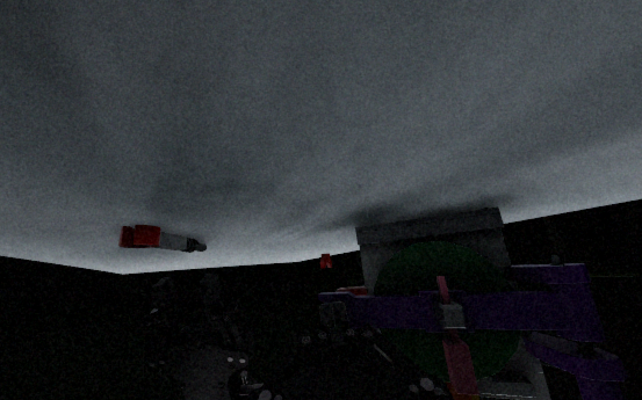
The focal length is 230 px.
Q1. Not the pixel distance, the real one: how far is the pink block at pixel (457, 376) from the green disc at pixel (396, 280), in cm? Tell me briefly.
A1. Around 6.3 cm, point to point.

Q2. The green disc at pixel (396, 280) further away than the pink block at pixel (457, 376)? Yes or no?
A2. Yes.

Q3. Estimate depth: the purple bar at pixel (575, 321). In cm, please. Tell me briefly.
A3. 13.4 cm from the camera.

Q4. Tell me the distance from the viewpoint to the spot at pixel (526, 365). In cm, please. Answer in a sentence.
A4. That's 16.5 cm.

Q5. which of the spot at pixel (536, 41) and the spot at pixel (114, 305) does the camera see from farther away
Answer in a sentence.
A5. The more distant is the spot at pixel (114, 305).

Q6. Which lies at a shorter distance from the camera: the spot at pixel (583, 375) or the spot at pixel (125, 281)? Answer in a sentence.
A6. Pretty sure it's the spot at pixel (583, 375).

Q7. distance camera the spot at pixel (1, 200)
In cm, please. Tell me briefly.
A7. Roughly 8.4 cm from the viewpoint.

Q8. What's the distance between the spot at pixel (114, 305) and the purple bar at pixel (575, 321), in cm? Answer in a sentence.
A8. That's roughly 175.1 cm.

